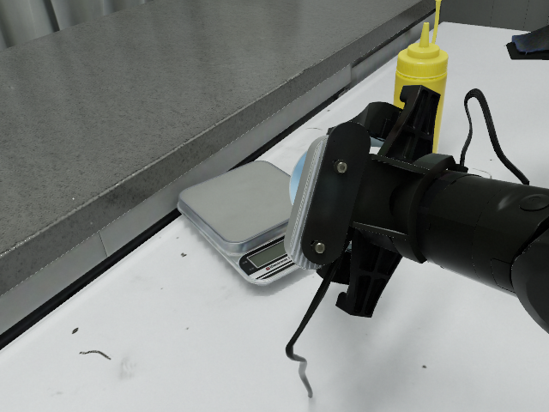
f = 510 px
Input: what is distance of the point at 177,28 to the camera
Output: 105.6 cm
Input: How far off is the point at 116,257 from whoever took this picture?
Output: 63.8 cm
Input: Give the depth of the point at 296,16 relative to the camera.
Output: 106.2 cm
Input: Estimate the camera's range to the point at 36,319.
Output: 56.8 cm
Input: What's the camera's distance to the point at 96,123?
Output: 70.4 cm
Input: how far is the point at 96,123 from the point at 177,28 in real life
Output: 43.7 cm
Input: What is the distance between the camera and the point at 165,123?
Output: 68.6 cm
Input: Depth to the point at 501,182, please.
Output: 26.7 cm
